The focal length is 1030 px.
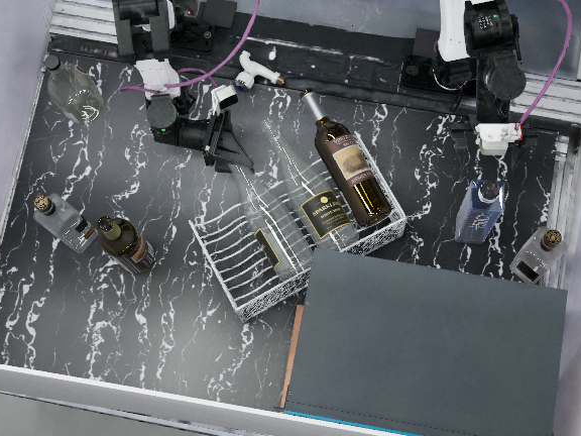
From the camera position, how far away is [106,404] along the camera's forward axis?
1.964 metres

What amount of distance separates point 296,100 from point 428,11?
0.344m

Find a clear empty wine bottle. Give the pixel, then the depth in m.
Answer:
(336, 236), 1.915 m

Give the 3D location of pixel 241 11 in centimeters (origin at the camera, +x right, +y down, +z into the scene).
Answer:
(-10.6, -44.6, 223.3)

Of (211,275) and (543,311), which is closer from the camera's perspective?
(543,311)

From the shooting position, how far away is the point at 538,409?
1.695 meters

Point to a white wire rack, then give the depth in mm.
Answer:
[237,309], 1927 mm

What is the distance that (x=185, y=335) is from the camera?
207.6 cm

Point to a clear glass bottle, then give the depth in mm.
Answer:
[278,233], 1923 mm

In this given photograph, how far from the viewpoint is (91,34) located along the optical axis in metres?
2.243

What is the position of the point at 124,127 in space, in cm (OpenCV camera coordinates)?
(-35.1, -19.1, 218.7)

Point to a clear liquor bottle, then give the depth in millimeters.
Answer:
(76, 233), 2020 millimeters

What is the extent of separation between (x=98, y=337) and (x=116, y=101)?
1.653 ft

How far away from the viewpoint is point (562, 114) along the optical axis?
215.1 centimetres

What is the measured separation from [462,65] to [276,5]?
0.455m

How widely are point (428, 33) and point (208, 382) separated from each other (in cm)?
86.0

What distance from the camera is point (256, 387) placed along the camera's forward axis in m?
2.044

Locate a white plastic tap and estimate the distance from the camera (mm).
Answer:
[247,76], 2160 mm

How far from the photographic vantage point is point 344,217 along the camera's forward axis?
1938 mm

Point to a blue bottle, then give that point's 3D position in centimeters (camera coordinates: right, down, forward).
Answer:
[472,216], at (33.0, -0.3, 186.7)

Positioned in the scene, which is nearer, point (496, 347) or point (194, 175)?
point (496, 347)

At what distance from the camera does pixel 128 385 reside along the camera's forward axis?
2.059 metres
